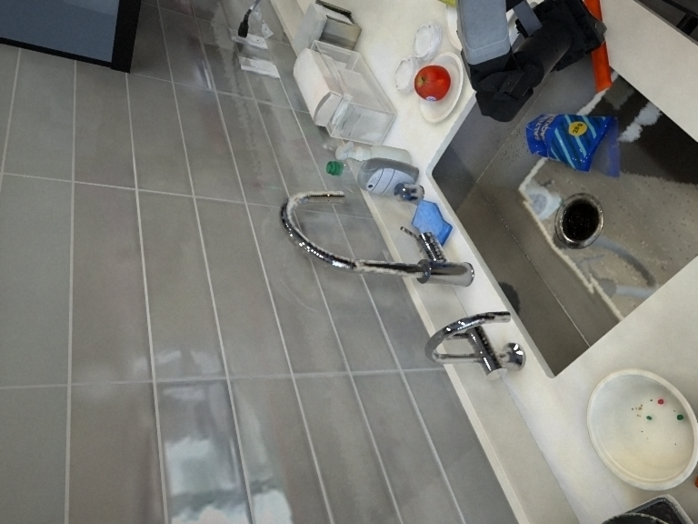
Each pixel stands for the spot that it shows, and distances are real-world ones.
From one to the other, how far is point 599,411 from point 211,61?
48.30 inches

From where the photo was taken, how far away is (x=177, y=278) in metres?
0.88

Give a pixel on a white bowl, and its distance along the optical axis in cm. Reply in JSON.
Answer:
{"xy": [615, 430], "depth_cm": 78.2}

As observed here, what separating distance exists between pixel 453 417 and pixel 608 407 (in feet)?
0.80

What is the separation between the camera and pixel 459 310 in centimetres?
109.5

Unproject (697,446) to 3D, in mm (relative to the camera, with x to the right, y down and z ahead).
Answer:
(421, 222, 654)

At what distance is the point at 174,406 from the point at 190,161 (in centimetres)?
55.5

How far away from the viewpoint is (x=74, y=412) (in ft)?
2.17

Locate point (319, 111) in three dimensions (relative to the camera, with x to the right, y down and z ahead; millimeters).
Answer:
(-70, -356, 1283)

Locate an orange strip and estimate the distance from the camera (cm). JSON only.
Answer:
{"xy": [603, 73], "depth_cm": 85.8}

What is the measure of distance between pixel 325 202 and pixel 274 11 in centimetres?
107.5

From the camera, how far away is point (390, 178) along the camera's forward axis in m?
1.23

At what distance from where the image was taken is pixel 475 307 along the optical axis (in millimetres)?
1076

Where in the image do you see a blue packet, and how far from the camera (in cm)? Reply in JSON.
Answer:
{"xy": [580, 149], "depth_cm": 103.9}

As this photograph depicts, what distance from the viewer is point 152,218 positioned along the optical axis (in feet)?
3.10

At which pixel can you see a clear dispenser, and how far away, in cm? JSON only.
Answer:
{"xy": [370, 97], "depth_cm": 136.1}

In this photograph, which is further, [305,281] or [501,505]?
[305,281]

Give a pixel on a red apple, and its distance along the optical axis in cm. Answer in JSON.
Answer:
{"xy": [429, 84], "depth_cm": 115.8}

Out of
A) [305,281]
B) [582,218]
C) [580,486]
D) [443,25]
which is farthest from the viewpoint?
[443,25]

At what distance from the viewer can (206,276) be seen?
0.91 meters

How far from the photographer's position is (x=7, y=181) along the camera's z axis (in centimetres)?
86.9

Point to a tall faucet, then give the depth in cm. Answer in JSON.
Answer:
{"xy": [434, 264], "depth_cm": 104.6}

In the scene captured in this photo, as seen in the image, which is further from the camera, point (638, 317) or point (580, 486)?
point (580, 486)
